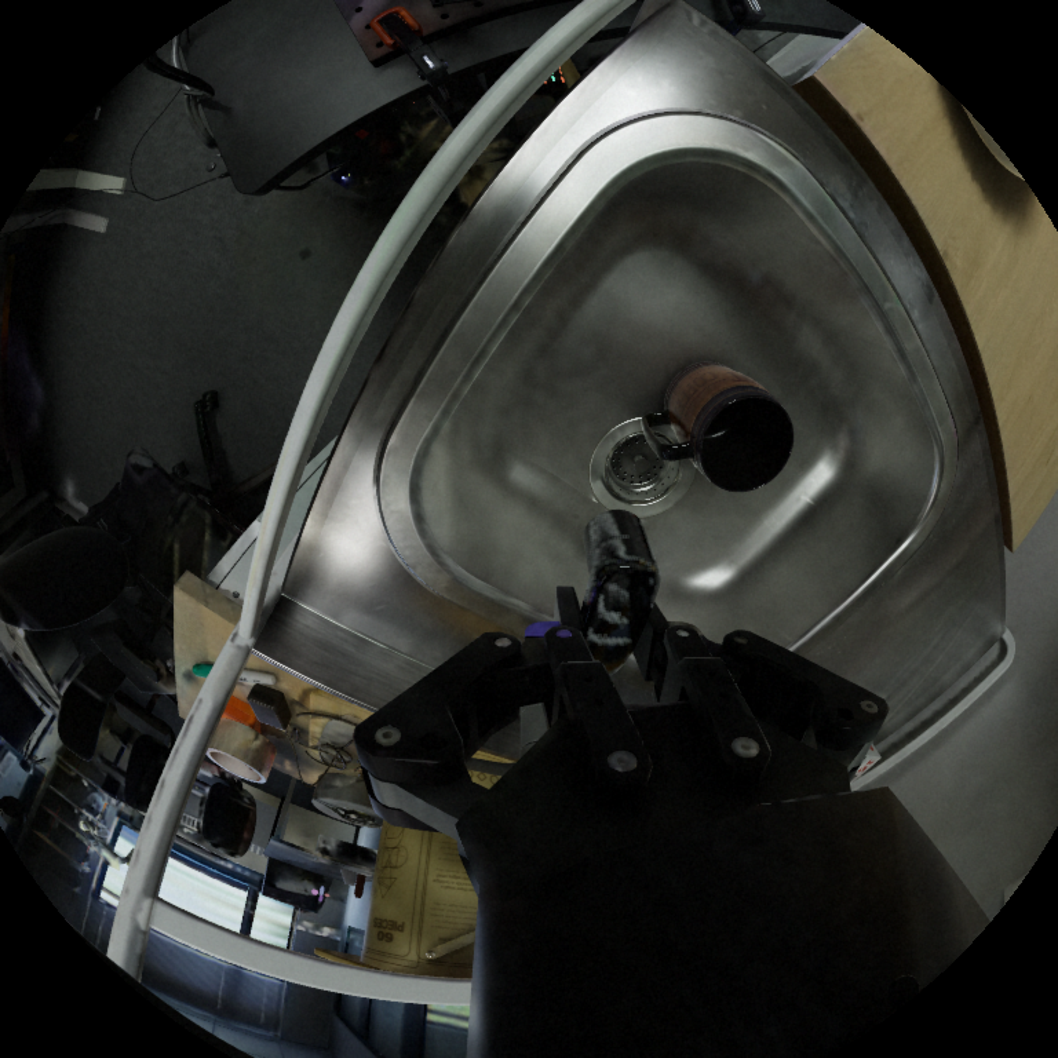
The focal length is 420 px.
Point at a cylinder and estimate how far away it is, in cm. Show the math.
Location: (606, 613)
Opposite edges: (585, 591), (657, 594)
Size in pixels = sqrt((657 - 585)^2 + (594 - 591)^2) = 72 px
True size ≈ 2.3 cm
Depth = focal length * true size / size in pixels = 420 * 2.3 / 72 = 13.4 cm
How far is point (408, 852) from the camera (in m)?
0.337
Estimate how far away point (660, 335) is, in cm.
34.4
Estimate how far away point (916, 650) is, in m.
0.408
